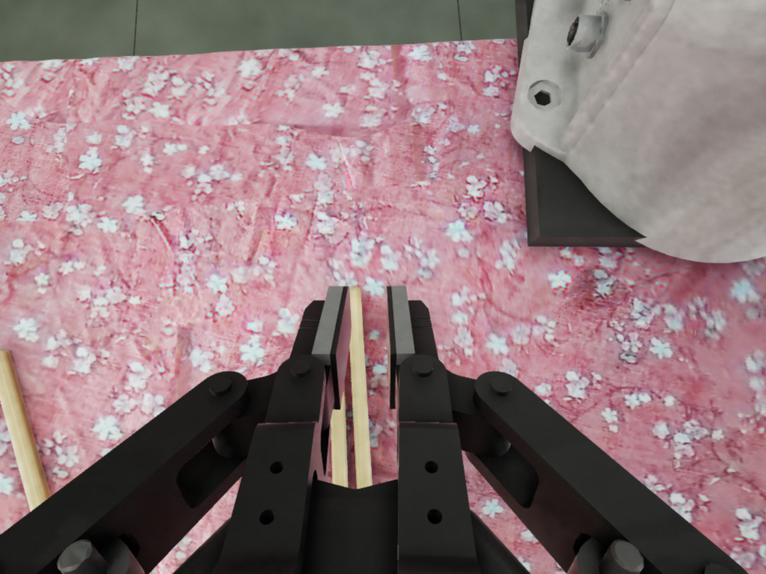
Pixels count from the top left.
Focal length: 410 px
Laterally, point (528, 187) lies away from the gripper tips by 8.0 cm to the right.
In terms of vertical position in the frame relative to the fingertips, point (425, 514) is further down.
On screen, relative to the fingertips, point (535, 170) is higher.
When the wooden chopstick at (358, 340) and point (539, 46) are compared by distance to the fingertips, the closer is the wooden chopstick at (358, 340).
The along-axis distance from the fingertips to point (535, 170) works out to 8.6 cm.
